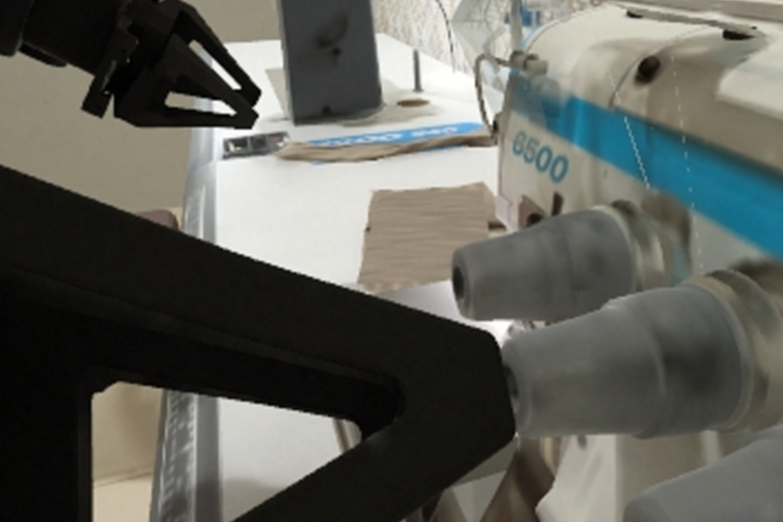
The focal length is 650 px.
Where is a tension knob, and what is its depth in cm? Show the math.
Location: (592, 378)
Edges: (610, 301), (637, 439)
Span in the image = √((637 - 610)² + (439 - 301)²) = 141 px
True span ≈ 2.2 cm
Depth = focal length · true span / span in the image = 650 · 2.2 / 141 = 10.1 cm
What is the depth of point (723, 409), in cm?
9.9
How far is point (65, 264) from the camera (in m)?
0.06
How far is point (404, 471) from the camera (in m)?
0.07
